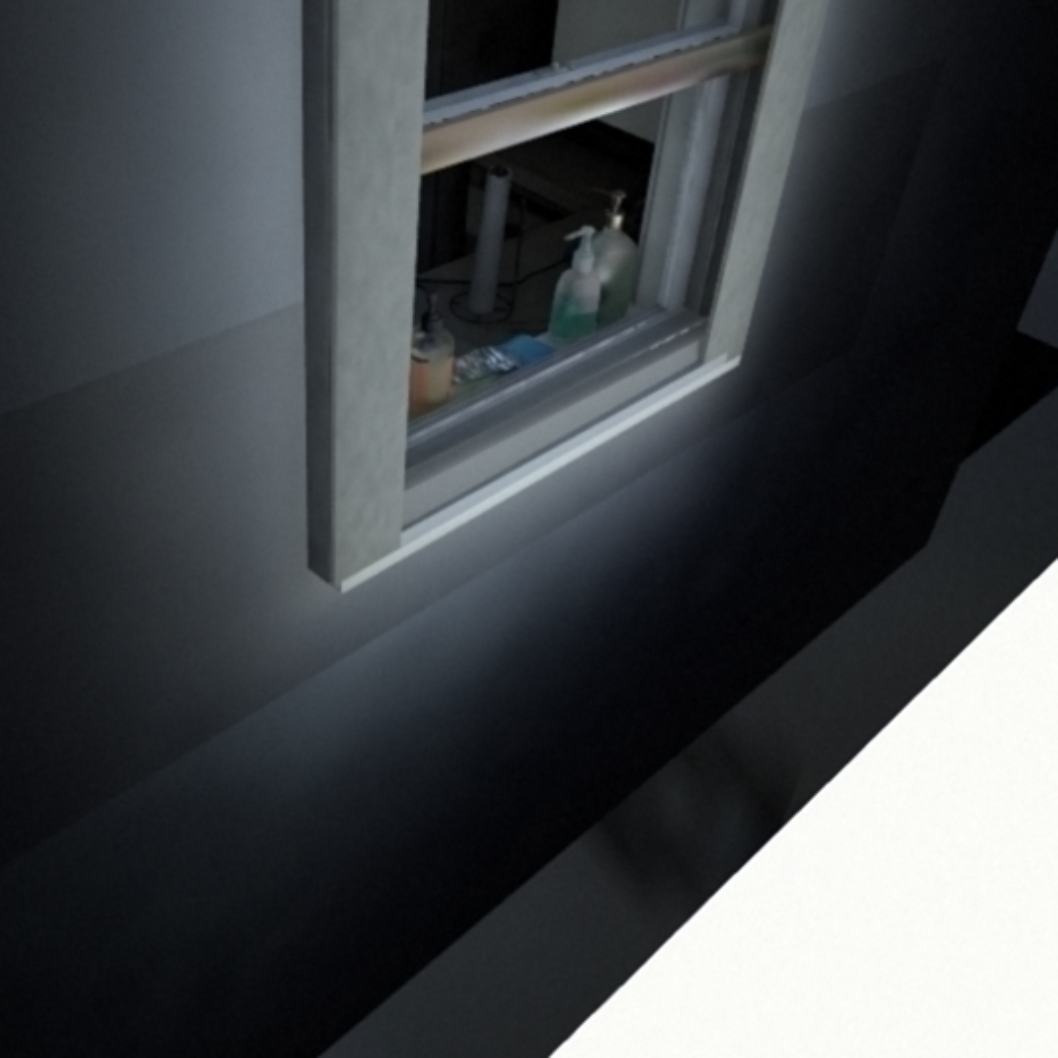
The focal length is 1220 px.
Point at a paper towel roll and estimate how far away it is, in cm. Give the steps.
Position in the image: (480, 297)
Edge pixels: (479, 313), (500, 166)
Span in the image = √((500 - 479)² + (313 - 166)²) = 148 px
True span ≈ 28.3 cm
Distance from the camera = focal length × true span / span in the image = 1220 × 28.3 / 148 = 233.3 cm
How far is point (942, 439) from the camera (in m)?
2.985
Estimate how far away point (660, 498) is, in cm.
198.7
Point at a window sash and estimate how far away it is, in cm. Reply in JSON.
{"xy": [685, 235], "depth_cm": 173.2}
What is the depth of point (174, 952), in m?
1.615
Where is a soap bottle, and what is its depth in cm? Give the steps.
Position in the image: (573, 302)
Edge pixels: (569, 339), (580, 272)
Span in the image = √((580 - 569)² + (339 - 272)²) = 68 px
True span ≈ 10.3 cm
Distance from the camera = focal length × true span / span in the image = 1220 × 10.3 / 68 = 184.8 cm
